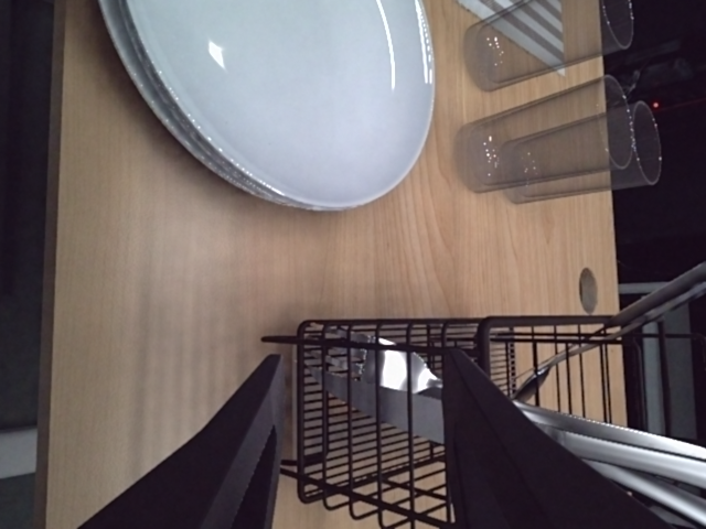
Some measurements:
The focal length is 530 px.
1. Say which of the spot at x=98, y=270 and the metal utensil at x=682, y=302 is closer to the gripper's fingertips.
The spot at x=98, y=270
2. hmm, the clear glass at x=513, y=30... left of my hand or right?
Right
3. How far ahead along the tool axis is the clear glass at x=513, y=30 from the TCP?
Roughly 34.1 cm
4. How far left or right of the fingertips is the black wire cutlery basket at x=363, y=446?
0.3 cm right
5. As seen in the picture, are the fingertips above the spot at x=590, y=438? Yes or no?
Yes
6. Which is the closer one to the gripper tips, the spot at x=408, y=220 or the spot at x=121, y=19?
The spot at x=121, y=19
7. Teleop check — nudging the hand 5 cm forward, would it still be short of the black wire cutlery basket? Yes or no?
Yes
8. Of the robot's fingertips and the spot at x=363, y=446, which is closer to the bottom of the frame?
The spot at x=363, y=446
